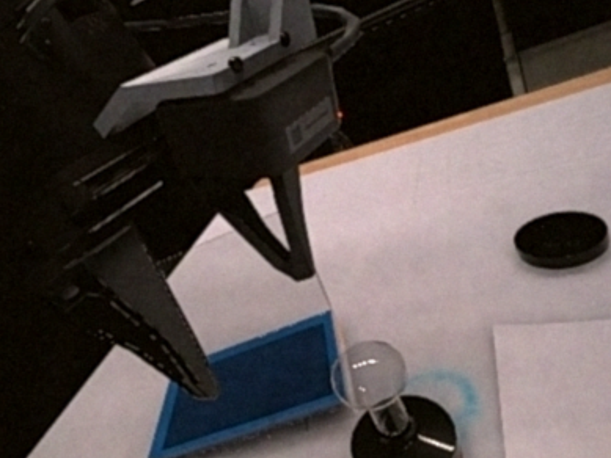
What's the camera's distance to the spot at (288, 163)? I'd say 13.0 centimetres.
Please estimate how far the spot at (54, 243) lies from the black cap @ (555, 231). I get 32.1 centimetres.
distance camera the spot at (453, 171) Maybe 49.8 centimetres.
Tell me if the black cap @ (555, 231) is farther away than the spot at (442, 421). Yes
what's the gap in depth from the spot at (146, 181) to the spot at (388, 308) It's 16.2 centimetres deeper.
